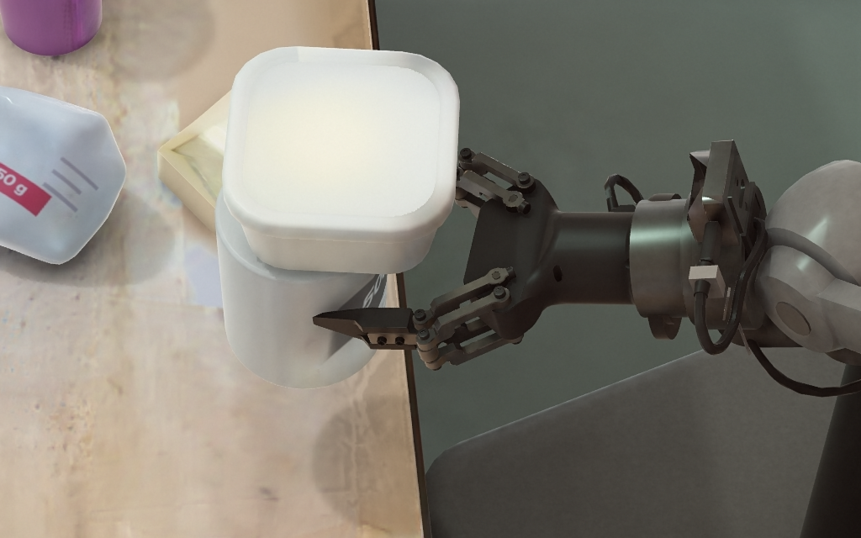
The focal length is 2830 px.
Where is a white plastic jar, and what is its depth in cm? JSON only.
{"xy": [345, 214], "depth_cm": 145.1}
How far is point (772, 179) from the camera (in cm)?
295.4
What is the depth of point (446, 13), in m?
3.074
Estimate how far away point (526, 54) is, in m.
3.044
